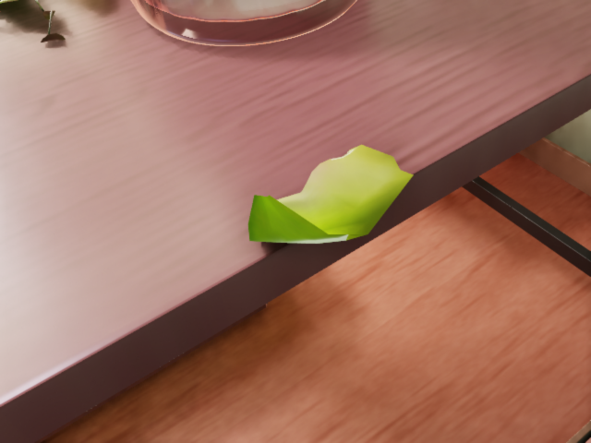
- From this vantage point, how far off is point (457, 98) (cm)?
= 18
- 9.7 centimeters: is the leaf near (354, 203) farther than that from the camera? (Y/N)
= Y
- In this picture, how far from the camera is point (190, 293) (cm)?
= 13
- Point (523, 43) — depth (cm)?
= 20
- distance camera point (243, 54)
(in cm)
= 21
